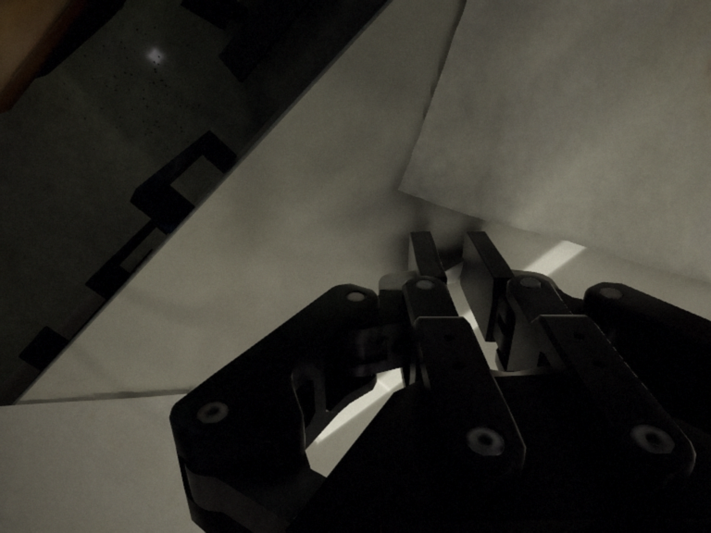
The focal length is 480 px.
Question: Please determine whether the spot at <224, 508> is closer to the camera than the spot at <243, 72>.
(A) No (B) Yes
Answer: (B) Yes

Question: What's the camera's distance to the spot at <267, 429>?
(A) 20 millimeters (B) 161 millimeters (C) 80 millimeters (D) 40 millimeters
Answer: (C) 80 millimeters

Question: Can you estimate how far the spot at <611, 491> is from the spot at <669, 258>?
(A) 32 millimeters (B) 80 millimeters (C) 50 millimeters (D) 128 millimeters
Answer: (D) 128 millimeters

